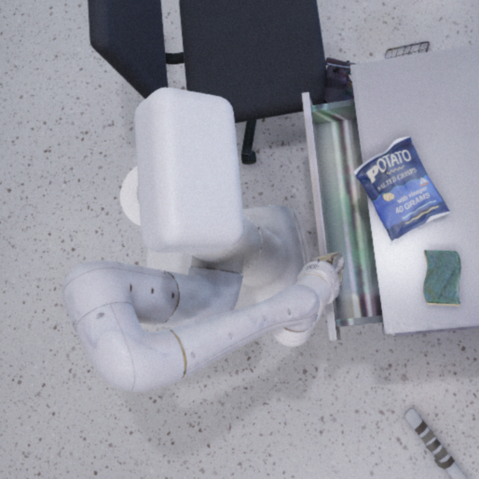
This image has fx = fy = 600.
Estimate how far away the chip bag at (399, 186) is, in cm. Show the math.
True size ≈ 17.4 cm
Edges: (381, 152), (420, 225)
Size in the image = √((420 - 381)² + (225 - 152)²) = 83 px
Depth = focal length × true size / size in the image = 600 × 17.4 / 83 = 125.8 cm
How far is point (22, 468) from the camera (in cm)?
223.0
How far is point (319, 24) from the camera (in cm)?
184.4
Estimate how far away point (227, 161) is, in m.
0.864
